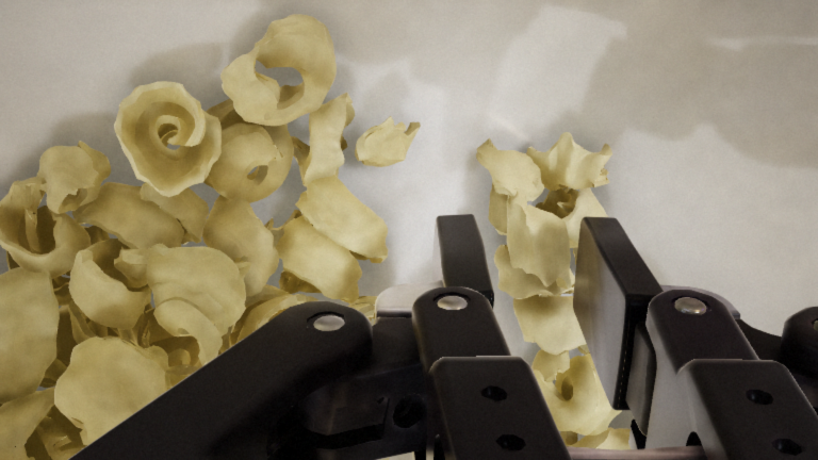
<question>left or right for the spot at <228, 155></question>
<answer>Left</answer>
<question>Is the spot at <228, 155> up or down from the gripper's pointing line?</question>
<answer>Up</answer>
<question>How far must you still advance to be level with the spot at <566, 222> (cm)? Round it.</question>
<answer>Around 1 cm</answer>
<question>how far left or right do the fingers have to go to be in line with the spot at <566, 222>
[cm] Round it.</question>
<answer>Right 1 cm</answer>
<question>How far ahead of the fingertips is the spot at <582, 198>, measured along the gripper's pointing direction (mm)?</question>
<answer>Around 17 mm</answer>
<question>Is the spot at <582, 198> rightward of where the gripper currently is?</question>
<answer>Yes</answer>
